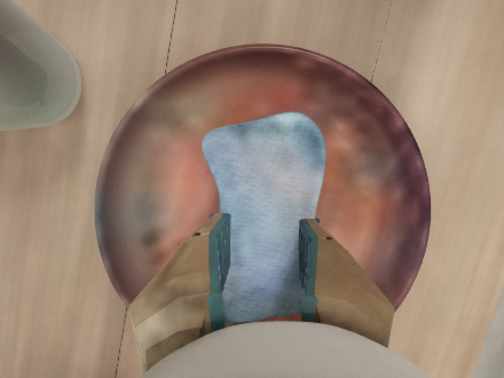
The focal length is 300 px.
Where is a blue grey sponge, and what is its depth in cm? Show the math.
Location: (256, 195)
Edges: (260, 119), (286, 315)
Apparent size = √((286 − 260)² + (315 − 119)²) = 198 px
True size ≈ 12.0 cm
Distance = focal length × true size / apparent size = 300 × 12.0 / 198 = 18.2 cm
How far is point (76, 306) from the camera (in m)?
0.245
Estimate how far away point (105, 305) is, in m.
0.245
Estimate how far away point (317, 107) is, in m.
0.201
